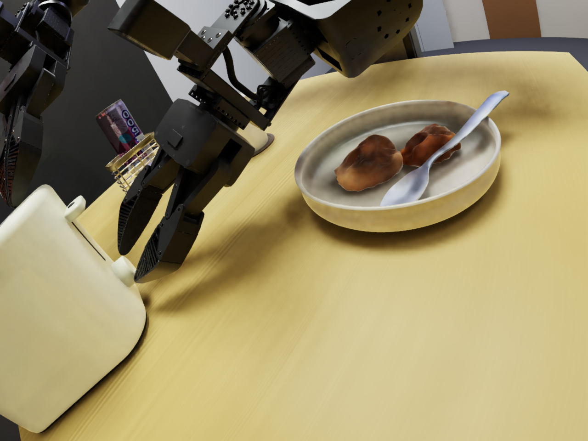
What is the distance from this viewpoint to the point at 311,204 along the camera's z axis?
26.3 cm

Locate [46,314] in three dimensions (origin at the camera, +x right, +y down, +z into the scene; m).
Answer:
(-0.197, 0.075, 0.170)

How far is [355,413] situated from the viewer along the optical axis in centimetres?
13.6

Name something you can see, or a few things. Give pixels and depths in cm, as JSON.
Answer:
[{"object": "metal wire utensil holder", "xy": [116, 165], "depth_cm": 47.9}, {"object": "silver spoon", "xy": [407, 187], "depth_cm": 24.6}]

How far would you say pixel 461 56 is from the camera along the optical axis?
0.520 metres

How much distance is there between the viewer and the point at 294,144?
0.444 m

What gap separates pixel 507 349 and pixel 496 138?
175 millimetres

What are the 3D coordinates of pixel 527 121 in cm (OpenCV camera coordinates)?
(27.6, -11.7, 26.3)

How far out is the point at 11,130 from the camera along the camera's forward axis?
189 mm

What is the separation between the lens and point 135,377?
0.209m

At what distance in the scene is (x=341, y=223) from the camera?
23.6 cm

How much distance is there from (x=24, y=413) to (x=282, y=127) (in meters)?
0.574

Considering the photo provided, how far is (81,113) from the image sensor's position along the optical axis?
3.885ft

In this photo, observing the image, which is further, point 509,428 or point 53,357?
point 53,357

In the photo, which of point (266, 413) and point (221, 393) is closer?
point (266, 413)

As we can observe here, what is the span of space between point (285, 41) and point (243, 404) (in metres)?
0.280

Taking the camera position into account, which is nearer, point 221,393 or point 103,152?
point 221,393

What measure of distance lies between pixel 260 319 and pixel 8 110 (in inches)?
13.59
